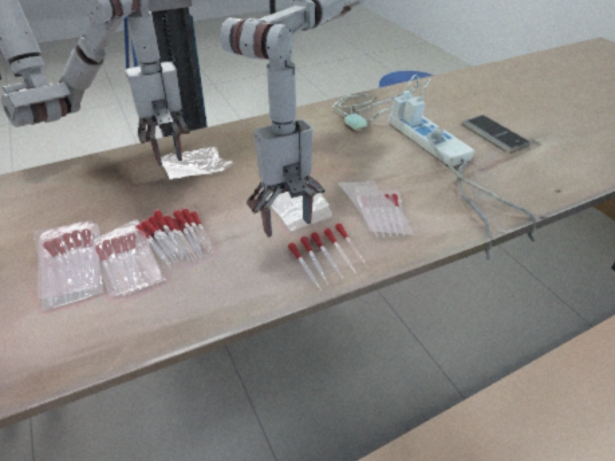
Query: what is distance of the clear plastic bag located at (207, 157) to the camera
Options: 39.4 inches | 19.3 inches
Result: 39.4 inches
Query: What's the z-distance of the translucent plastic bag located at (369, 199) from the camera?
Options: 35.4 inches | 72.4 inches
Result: 35.4 inches
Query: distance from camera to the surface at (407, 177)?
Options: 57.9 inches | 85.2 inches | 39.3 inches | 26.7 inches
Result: 39.3 inches
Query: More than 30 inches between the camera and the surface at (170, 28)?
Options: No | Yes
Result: Yes
